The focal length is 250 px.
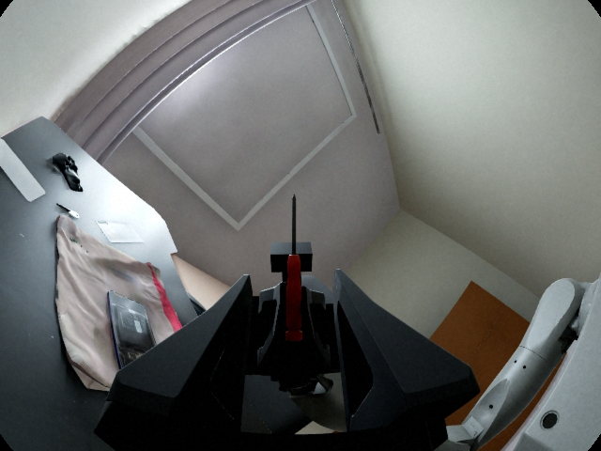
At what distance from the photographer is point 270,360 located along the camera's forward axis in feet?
0.511

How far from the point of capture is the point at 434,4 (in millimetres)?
907

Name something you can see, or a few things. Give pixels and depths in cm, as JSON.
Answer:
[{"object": "phone back cover", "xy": [110, 230], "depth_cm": 44.1}, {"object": "light grey rectangular sheet", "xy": [29, 181], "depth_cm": 24.9}, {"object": "small red handled screwdriver", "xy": [296, 303], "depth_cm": 12.7}, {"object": "folded pale pink cloth", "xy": [103, 260], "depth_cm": 34.2}]

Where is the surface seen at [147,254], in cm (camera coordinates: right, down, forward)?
(-37.2, 7.0, 53.5)

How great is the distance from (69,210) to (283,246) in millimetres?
420

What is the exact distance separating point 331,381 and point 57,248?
42.2 centimetres

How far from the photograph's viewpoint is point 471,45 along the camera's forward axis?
962 mm

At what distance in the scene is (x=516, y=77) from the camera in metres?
0.875

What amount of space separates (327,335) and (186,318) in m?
0.388

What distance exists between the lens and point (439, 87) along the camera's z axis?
1421 millimetres

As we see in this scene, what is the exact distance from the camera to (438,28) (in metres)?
1.039

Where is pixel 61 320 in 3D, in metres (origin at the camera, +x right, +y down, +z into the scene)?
(-0.268, 0.107, 0.176)

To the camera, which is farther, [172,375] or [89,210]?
[89,210]

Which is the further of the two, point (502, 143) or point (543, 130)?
point (502, 143)

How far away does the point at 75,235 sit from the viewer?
0.304 m

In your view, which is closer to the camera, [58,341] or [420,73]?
[58,341]

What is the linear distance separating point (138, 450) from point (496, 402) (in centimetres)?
61.8

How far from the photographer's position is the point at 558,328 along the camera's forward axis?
28.9 centimetres
